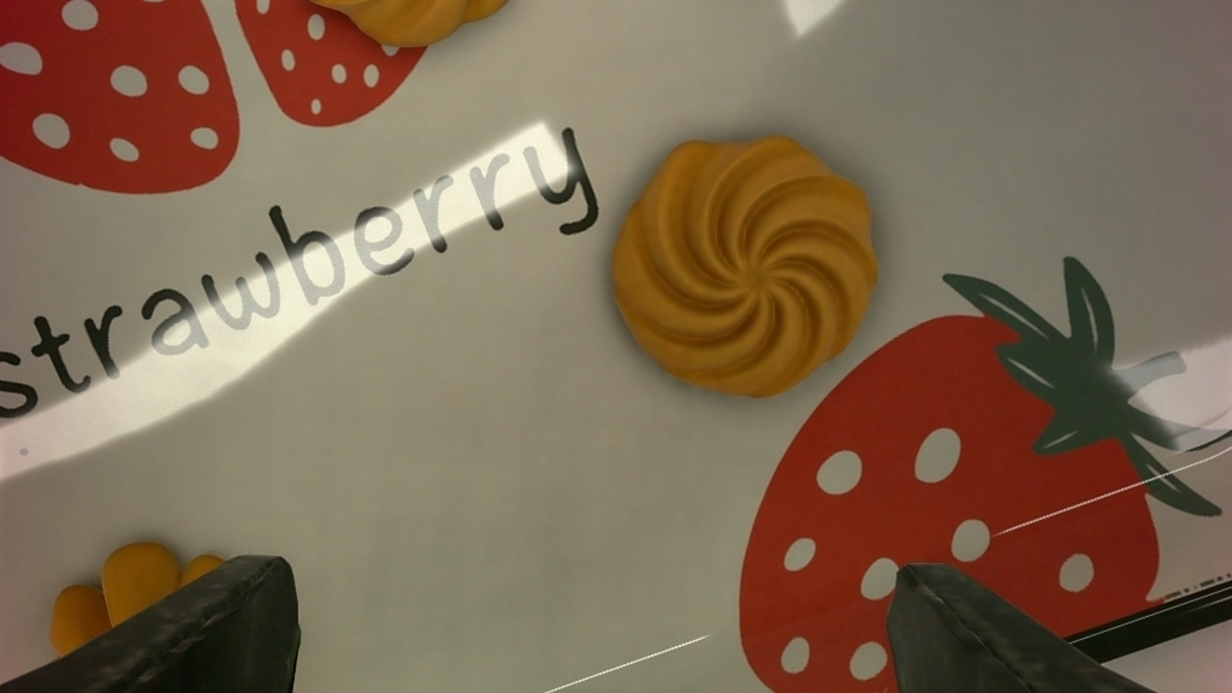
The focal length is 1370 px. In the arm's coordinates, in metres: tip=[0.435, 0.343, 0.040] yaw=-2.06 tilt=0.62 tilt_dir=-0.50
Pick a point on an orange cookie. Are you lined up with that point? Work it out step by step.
Orange cookie: at (717, 306)
Spot straight below the gripper: (603, 389)
Gap right in the image ≈ 0.018 m
Gap up in the image ≈ 0.017 m
Image right, in the arm's axes = (cos(yaw), sin(yaw)) = (cos(-2.06), sin(-2.06)) = (-0.470, -0.883)
Image up, in the arm's axes = (-sin(yaw), cos(yaw)) = (0.883, -0.470)
Move = gap right × image right + gap up × image up = 0.018 × (-0.470, -0.883) + 0.017 × (0.883, -0.470) = (0.007, -0.024) m
Goal = tip + move = (0.435, 0.343) + (0.007, -0.024) = (0.442, 0.319) m
Length of the move = √(0.007² + (-0.024)²) = 0.025 m
Lined up (within 0.02 m)? 0.025 ≥ 0.02, so no
